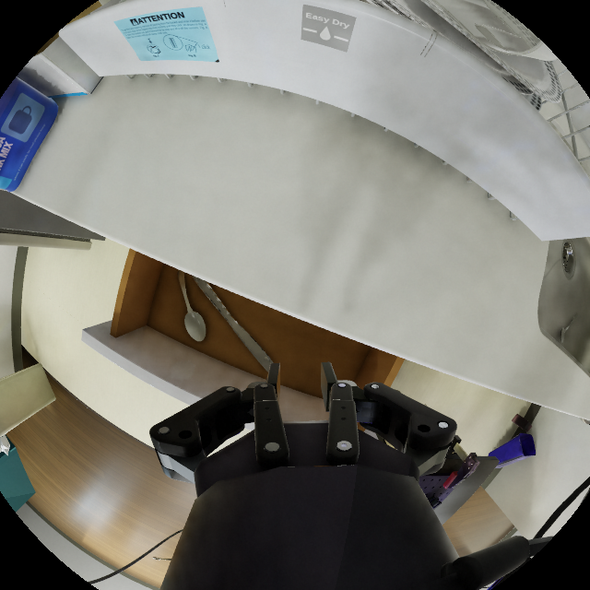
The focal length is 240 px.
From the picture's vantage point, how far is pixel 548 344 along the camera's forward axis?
0.220 meters

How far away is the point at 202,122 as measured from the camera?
18.7 cm

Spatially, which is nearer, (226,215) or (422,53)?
(422,53)

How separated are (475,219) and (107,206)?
39.0 cm

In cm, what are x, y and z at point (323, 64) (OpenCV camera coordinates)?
(1.9, -15.7, 11.3)

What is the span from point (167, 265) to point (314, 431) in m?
0.356

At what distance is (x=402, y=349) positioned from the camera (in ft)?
0.699

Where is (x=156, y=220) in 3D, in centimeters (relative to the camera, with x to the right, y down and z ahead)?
(-13.0, -7.0, 19.7)

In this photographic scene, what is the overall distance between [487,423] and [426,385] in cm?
77.4

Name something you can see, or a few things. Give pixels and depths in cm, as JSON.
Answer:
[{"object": "table knife", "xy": [246, 341], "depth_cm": 36.7}, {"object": "white panel", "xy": [449, 92], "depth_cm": 9.2}, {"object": "spoon", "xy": [198, 335], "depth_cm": 36.4}]

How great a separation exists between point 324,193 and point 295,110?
9.3cm

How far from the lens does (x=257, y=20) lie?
3.21 inches

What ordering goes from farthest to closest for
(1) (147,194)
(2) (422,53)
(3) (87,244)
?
1. (3) (87,244)
2. (1) (147,194)
3. (2) (422,53)

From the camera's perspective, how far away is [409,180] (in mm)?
197

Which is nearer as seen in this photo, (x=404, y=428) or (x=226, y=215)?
(x=404, y=428)

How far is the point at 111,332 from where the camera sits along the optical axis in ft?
0.910

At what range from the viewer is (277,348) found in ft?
1.224

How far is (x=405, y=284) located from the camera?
207 mm
